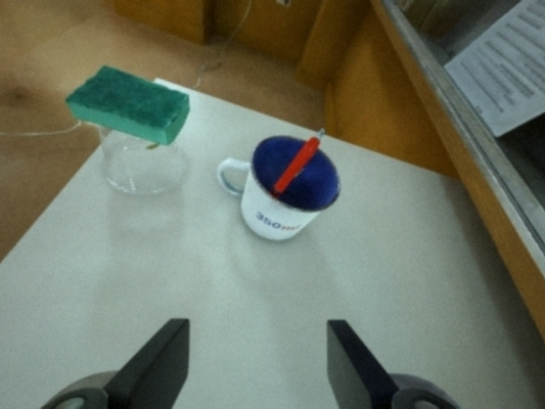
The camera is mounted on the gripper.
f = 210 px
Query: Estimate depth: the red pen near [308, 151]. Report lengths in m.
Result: 0.235 m, roughly.
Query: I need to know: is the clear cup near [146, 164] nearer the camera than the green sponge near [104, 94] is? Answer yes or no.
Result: no
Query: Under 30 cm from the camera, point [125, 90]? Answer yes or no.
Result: yes
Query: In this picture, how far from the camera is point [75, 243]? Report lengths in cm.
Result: About 20.2 cm from the camera.
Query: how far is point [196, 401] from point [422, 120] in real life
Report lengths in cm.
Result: Roughly 103.9 cm in a straight line.
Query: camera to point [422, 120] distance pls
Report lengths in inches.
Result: I'd estimate 32.9 in.
